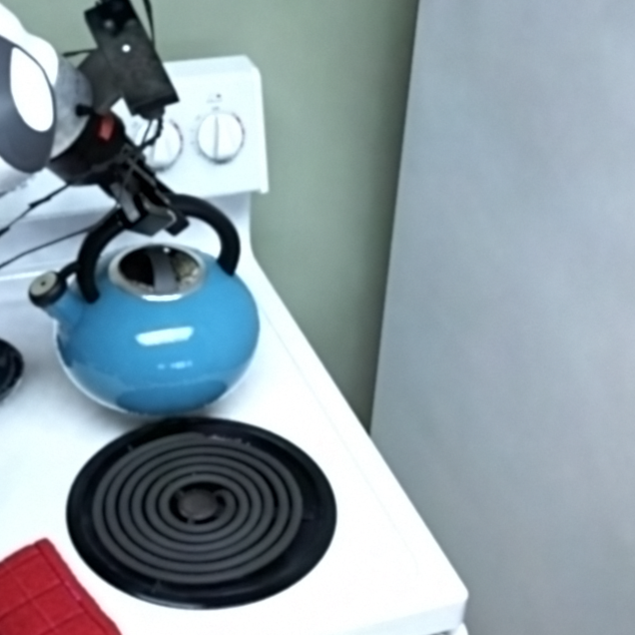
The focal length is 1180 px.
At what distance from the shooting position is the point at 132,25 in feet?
3.15

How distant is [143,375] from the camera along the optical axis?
3.514 feet

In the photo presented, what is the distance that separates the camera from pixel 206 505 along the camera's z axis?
1079 millimetres

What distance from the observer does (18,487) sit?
1095 mm

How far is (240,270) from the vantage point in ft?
4.67

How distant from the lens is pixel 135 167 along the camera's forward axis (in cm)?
101.3

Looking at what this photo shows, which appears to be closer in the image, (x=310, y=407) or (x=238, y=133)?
(x=310, y=407)

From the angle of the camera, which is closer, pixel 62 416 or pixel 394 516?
pixel 394 516

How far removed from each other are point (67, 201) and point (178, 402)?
314mm

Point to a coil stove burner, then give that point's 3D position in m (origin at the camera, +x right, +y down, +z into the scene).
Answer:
(200, 509), at (-0.106, 0.173, 1.074)

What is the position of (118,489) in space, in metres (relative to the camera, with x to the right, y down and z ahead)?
(-0.184, 0.159, 1.094)

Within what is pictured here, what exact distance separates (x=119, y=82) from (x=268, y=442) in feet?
1.36

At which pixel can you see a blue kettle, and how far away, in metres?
[191,372], 1.080 metres

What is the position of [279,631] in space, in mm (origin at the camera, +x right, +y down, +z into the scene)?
(-31, 255, 974)

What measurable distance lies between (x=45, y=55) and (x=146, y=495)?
1.455 feet

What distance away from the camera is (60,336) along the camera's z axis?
1.11 metres

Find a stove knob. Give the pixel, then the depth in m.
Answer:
(212, 139), 1.313 m

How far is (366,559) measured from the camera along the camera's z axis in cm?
105.6

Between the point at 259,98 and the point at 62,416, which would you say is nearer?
the point at 62,416

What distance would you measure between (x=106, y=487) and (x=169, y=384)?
115 mm
